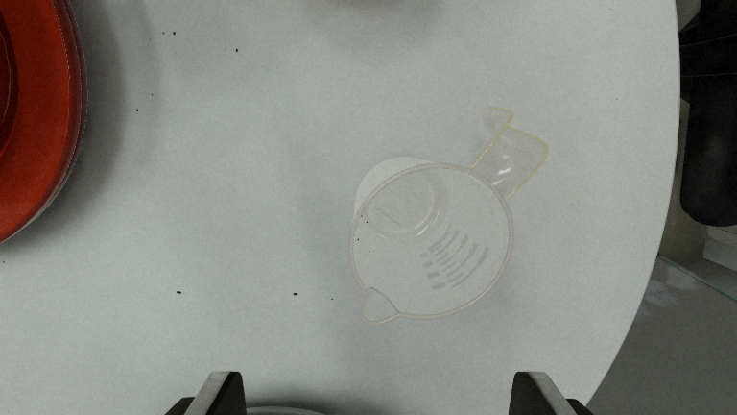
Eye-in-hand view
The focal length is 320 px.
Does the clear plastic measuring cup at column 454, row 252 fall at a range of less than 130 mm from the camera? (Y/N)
N
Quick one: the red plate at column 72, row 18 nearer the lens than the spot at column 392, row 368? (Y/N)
Y
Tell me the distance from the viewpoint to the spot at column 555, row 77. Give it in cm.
Roughly 22.4 cm
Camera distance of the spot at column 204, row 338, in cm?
Roughly 26.0 cm
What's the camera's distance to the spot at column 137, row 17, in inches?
Roughly 7.6 in
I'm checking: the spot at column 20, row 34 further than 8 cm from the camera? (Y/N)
Y
